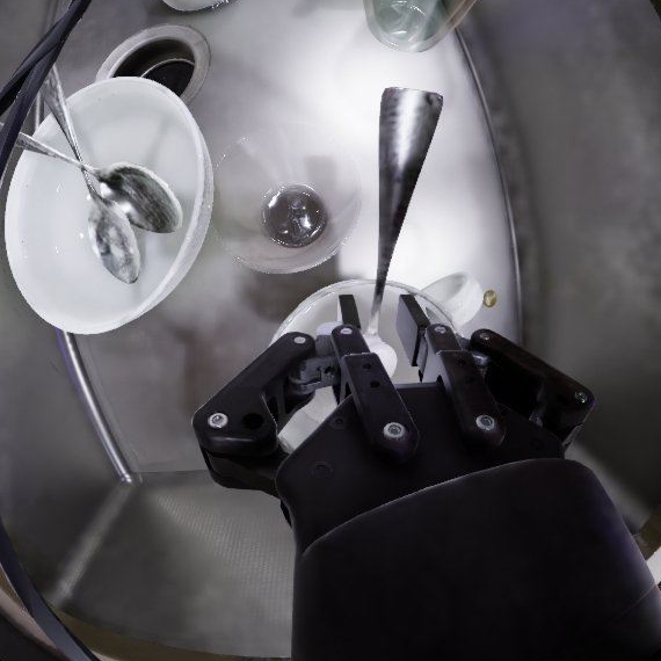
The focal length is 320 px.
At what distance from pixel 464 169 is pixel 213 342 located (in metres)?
0.228

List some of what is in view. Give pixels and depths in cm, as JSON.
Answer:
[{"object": "small silver spoon", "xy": [59, 110], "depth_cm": 12.3}, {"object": "white bowl", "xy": [139, 242], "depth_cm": 16.4}, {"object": "small glass", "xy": [287, 222], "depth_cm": 20.2}]

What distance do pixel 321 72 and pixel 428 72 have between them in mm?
82

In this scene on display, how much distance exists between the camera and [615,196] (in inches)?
4.68

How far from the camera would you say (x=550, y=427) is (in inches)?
3.42

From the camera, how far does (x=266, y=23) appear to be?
173 mm

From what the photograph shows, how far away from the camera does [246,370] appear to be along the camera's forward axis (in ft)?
0.335

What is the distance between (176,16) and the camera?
0.164 meters

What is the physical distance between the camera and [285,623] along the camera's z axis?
128 millimetres

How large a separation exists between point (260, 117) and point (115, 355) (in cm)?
22.3

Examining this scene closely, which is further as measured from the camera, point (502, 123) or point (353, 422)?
point (502, 123)

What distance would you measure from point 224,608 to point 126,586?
3.18 inches

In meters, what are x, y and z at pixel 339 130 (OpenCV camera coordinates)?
(0.007, -0.142, 0.200)

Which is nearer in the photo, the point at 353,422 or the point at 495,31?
the point at 353,422

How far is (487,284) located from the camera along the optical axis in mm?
227

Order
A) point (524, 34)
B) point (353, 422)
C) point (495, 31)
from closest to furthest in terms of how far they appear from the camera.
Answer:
point (353, 422) → point (524, 34) → point (495, 31)

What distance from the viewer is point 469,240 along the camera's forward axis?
0.219 metres

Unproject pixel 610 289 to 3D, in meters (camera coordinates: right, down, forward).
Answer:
(0.168, -0.023, 0.142)
